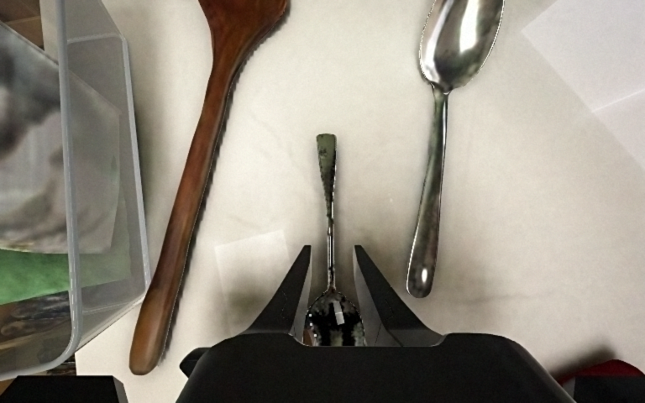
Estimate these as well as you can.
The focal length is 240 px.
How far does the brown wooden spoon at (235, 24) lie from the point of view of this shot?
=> 19.2 centimetres
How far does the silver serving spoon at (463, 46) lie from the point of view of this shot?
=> 18.9 centimetres
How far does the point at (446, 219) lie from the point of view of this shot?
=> 17.7 centimetres
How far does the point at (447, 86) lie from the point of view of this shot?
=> 19.0 centimetres
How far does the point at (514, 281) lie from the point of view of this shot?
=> 17.2 centimetres
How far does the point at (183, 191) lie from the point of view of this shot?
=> 16.1 centimetres
